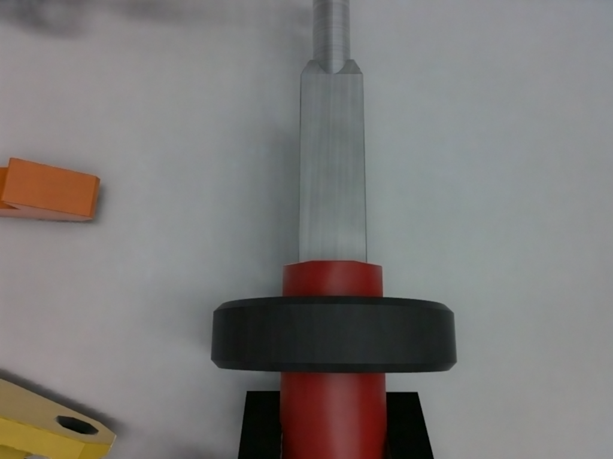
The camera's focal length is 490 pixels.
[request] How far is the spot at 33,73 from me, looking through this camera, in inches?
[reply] 6.0 inches, roughly.
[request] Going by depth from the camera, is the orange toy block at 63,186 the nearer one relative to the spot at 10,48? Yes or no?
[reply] yes
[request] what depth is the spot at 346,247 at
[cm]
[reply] The camera is 9.9 centimetres from the spot at 346,247.
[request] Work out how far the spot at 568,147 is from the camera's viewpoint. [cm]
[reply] Approximately 15.5 centimetres.
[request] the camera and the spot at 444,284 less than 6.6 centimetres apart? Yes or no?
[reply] no
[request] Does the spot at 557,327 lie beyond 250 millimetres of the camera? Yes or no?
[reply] no
